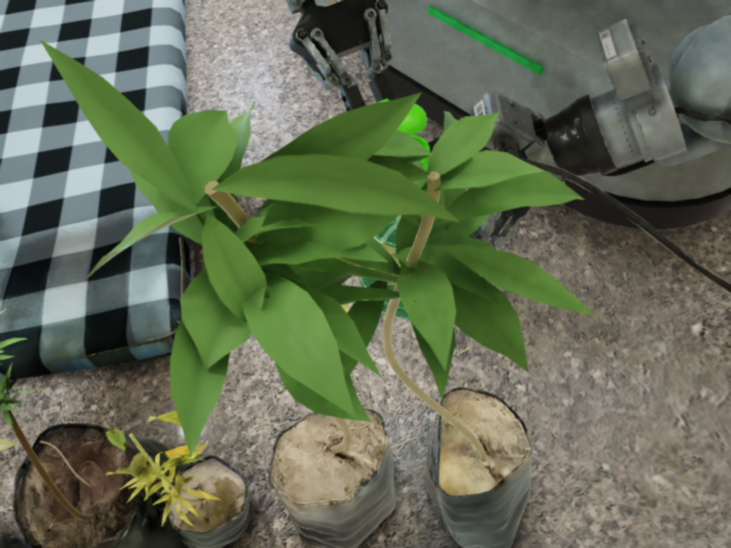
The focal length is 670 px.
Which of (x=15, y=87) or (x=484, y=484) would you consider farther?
(x=15, y=87)

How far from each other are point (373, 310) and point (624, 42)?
278 millimetres

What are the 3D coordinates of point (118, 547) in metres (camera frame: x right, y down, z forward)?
(-0.215, 0.238, 0.584)

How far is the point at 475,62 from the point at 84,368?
579 mm

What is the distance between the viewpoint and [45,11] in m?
1.11

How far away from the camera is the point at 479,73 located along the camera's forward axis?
771mm

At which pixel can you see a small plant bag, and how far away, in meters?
(197, 502), 0.629 meters

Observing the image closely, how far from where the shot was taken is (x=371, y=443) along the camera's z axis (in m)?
0.61

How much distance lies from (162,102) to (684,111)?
0.72 metres

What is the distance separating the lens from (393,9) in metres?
0.81

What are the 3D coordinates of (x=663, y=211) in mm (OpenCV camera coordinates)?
(333, -69, 747)

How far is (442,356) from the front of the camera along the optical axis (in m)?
0.32

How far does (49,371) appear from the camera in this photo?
0.79 m

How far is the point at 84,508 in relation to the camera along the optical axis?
606mm

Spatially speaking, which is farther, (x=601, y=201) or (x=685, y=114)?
(x=601, y=201)

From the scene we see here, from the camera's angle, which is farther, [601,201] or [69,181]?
[69,181]

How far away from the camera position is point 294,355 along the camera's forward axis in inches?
10.34

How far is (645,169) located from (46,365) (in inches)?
27.68
